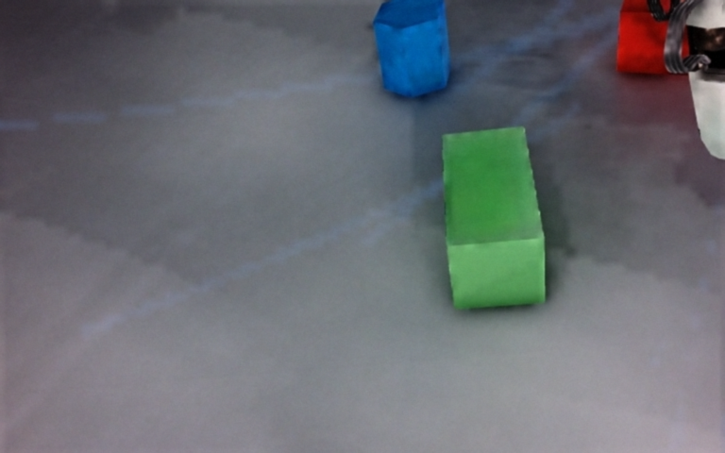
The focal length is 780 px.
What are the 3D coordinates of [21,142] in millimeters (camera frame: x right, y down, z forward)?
(-169, -41, 383)

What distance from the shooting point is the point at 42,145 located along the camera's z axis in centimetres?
37.8

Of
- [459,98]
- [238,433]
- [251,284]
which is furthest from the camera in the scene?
[459,98]

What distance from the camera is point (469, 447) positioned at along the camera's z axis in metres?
0.217

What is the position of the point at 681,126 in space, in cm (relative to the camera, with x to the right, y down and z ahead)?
(12.6, -4.0, 30.8)

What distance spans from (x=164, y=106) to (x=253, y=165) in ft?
0.262

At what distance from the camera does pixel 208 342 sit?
26.3cm

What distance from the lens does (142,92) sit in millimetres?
401

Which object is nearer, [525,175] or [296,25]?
[525,175]

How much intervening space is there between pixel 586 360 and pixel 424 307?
0.181 feet

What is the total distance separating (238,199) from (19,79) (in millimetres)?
197

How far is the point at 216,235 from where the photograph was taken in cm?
30.5

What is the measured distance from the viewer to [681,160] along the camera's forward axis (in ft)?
0.959

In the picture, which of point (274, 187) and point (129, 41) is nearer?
point (274, 187)

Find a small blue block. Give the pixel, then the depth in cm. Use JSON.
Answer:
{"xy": [400, 42], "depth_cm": 33.7}

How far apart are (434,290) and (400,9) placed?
144 millimetres

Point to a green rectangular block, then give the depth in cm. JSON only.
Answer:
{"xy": [476, 227], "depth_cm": 24.0}

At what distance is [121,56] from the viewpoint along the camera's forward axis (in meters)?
0.437

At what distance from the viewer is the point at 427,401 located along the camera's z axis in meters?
0.230
